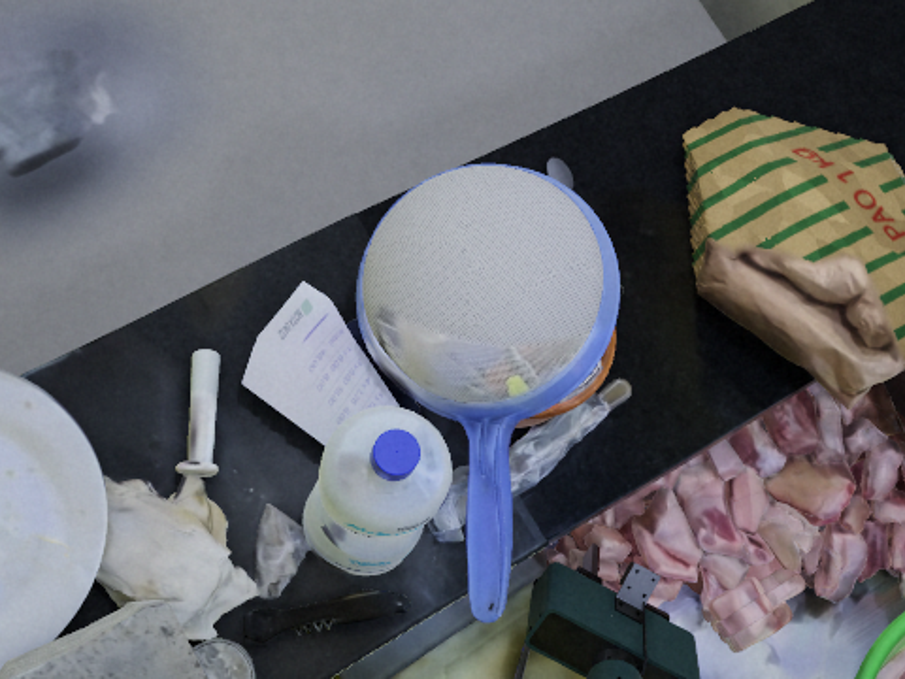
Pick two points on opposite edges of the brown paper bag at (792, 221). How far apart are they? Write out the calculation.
Actual size ≈ 30.3 cm
Edges: (718, 115), (900, 373)
Apparent size = √((900 − 718)² + (373 − 115)²) = 316 px
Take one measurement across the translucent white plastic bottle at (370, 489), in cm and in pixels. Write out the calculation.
Actual size ≈ 8.5 cm
Edges: (318, 471), (437, 512)
Apparent size = √((437 − 318)² + (512 − 471)²) = 126 px
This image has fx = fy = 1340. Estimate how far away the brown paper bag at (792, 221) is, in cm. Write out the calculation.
Depth = focal length × actual size / apparent size = 1340 × 30.3 / 316 = 128.5 cm
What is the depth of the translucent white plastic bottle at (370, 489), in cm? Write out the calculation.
Depth = focal length × actual size / apparent size = 1340 × 8.5 / 126 = 90.4 cm
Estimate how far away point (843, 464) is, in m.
1.34
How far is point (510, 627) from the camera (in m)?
1.29
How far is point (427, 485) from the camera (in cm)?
90.1
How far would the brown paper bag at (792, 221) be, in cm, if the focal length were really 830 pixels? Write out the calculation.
Depth = focal length × actual size / apparent size = 830 × 30.3 / 316 = 79.6 cm
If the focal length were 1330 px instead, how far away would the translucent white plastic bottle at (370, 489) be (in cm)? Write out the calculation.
Depth = focal length × actual size / apparent size = 1330 × 8.5 / 126 = 89.7 cm
